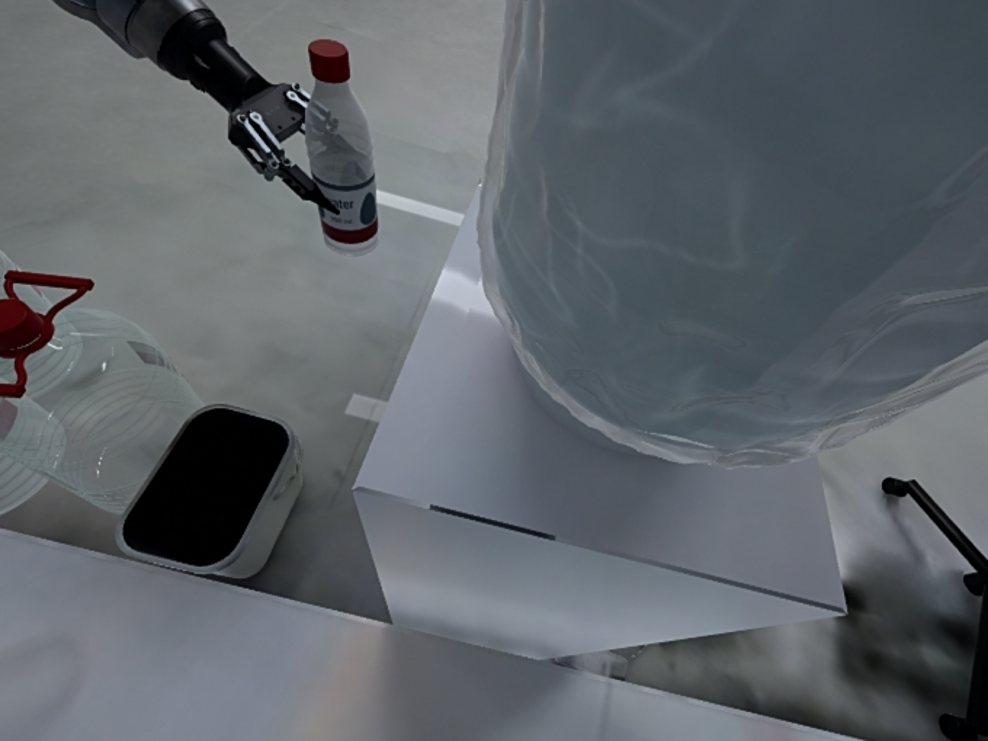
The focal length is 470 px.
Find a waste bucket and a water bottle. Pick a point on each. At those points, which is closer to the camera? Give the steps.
Waste bucket: at (182, 517), depth ≈ 90.2 cm
Water bottle: at (331, 147), depth ≈ 44.3 cm
Depths: 44.3 < 90.2
Answer: water bottle
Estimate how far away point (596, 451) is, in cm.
30.6
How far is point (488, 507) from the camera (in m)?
0.27
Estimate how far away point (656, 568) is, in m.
0.28
